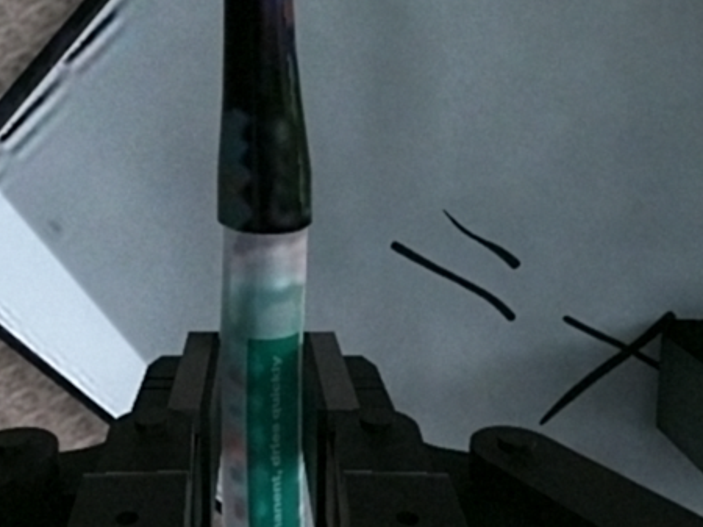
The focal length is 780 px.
- Tell me the distance between the camera and the surface at (286,383). In cm, please.
= 14.7
- is the surface at (410,268) closer than 50 cm to the camera
Write 1 for yes and 0 for no.
= 1
- Depth order question: does the surface at (222,474) come after the surface at (402,513) going away from the camera? Write 1 for yes and 0 for no.
= 1
